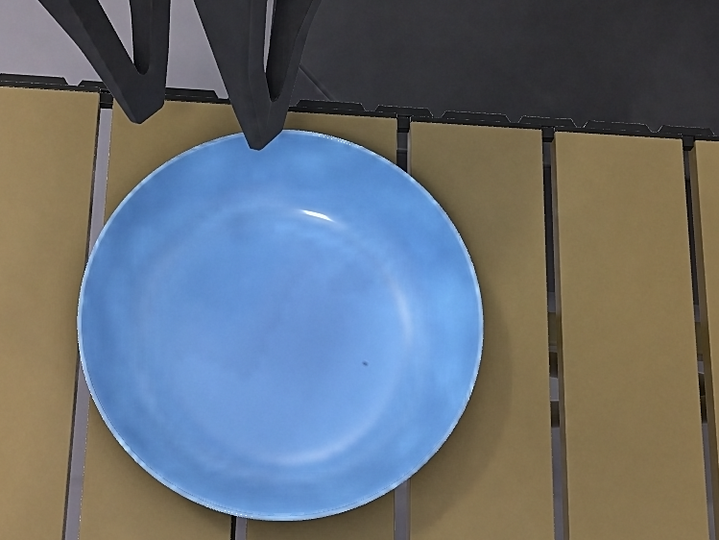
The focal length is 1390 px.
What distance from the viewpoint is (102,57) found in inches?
16.03

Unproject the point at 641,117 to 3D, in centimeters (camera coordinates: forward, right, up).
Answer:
(75.9, 15.5, 8.4)

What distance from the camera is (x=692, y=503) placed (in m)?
0.485

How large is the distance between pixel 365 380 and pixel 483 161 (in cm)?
9.6

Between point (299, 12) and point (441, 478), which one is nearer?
point (299, 12)

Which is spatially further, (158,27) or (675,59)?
(675,59)

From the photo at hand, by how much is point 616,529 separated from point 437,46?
355 millimetres

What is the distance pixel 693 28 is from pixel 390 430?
15.81 inches

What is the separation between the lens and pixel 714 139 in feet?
1.743

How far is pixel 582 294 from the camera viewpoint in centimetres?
50.5

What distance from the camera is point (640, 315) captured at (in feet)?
1.656

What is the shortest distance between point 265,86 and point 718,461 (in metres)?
0.216

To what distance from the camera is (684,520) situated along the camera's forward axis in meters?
0.482

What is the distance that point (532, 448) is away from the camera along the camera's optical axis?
0.485 meters

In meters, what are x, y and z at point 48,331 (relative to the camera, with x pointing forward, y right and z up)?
(0.481, -0.107, -0.021)

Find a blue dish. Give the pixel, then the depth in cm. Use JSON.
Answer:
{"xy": [355, 350], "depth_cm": 48.7}

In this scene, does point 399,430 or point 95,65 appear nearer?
point 95,65

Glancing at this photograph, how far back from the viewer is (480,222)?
0.510m
